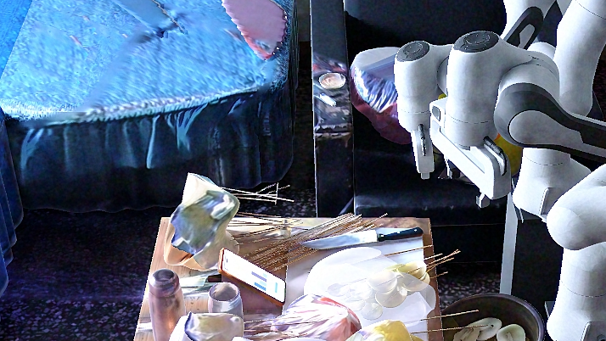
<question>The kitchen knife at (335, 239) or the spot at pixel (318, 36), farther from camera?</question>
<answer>spot at pixel (318, 36)</answer>
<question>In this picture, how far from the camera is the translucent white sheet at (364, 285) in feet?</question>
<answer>8.0</answer>
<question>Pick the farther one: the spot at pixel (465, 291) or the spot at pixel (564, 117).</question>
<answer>spot at pixel (465, 291)</answer>
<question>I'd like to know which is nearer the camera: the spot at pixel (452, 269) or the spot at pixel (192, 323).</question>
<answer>spot at pixel (192, 323)</answer>
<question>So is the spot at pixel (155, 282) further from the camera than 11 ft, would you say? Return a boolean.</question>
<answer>False</answer>
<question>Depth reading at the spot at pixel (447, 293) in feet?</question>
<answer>10.4</answer>
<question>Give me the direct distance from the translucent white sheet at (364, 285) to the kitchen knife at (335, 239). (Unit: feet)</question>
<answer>0.9</answer>
